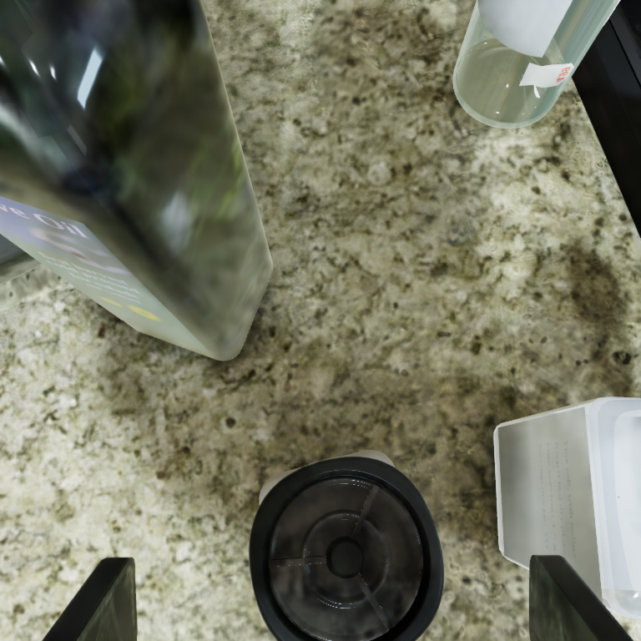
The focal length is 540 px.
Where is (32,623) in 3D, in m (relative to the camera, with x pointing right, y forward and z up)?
(-0.156, 0.291, -0.164)

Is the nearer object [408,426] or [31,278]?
[408,426]

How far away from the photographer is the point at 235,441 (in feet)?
1.037

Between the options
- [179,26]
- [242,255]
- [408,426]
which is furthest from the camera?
[408,426]

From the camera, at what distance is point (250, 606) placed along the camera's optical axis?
0.293m

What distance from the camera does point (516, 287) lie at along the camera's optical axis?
34.0 centimetres

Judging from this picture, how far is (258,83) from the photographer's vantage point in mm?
382

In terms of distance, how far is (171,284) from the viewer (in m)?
0.196

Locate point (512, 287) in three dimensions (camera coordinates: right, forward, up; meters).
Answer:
(0.121, 0.340, 0.021)

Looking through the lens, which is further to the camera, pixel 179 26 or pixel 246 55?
pixel 246 55

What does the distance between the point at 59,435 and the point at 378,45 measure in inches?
13.37

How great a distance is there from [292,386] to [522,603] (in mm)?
173

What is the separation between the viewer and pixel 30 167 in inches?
4.80

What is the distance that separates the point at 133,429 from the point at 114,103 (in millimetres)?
234

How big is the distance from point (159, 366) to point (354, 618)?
8.79 inches

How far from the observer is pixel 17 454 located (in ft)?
1.035

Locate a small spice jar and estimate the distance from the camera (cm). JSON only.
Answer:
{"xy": [330, 564], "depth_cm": 14.1}

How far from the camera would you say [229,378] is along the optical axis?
0.326 m
